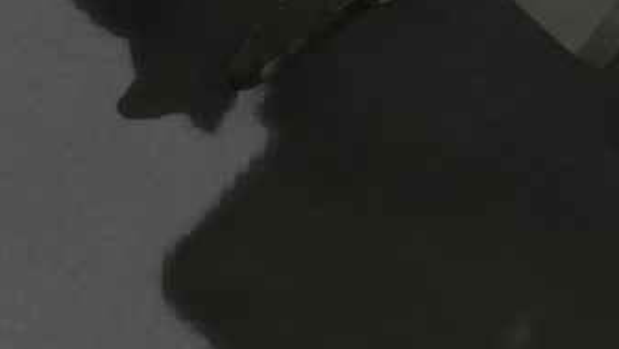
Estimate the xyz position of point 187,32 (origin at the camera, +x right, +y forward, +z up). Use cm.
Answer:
(-2.9, 120.4, 3.4)

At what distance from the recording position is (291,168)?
3.899ft

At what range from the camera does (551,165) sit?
119.1 cm

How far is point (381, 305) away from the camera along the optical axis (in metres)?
1.174

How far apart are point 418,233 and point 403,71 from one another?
4.3 cm

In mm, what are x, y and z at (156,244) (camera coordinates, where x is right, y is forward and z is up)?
(-36, 1179, -16)

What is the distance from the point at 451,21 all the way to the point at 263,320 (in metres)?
0.091

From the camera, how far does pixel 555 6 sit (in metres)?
1.088

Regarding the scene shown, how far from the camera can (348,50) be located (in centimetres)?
120.3

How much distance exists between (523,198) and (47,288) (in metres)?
0.114

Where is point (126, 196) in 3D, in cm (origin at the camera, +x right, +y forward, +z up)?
(-4.3, 118.4, -0.5)

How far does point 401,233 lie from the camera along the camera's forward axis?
3.878ft

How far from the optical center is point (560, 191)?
1189 millimetres

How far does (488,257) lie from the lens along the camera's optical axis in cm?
118.0

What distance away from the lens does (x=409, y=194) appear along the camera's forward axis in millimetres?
1187
